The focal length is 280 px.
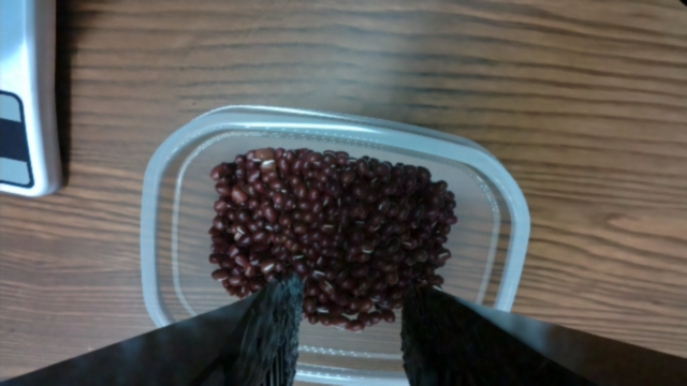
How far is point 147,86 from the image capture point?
0.175m

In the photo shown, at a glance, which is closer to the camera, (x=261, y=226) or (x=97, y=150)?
(x=261, y=226)

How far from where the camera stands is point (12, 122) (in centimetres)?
15.9

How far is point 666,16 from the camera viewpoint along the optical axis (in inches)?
6.56

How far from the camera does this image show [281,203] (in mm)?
140

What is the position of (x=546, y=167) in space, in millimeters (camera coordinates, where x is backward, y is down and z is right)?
(-184, -17, 134)

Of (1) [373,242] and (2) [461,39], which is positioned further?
(2) [461,39]

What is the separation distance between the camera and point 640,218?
0.191m

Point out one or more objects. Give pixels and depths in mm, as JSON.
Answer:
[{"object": "beans", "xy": [306, 163], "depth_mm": 140}]

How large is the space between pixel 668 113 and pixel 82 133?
37.4cm

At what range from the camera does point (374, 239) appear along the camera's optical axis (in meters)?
0.149

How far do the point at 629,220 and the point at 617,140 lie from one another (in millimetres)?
56

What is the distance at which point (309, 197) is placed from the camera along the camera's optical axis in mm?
146

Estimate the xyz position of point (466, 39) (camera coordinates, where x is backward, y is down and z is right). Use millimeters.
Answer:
(-169, -93, 74)

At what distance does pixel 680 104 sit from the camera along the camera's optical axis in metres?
0.176

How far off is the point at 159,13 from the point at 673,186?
1.133ft

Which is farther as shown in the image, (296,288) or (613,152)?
(613,152)
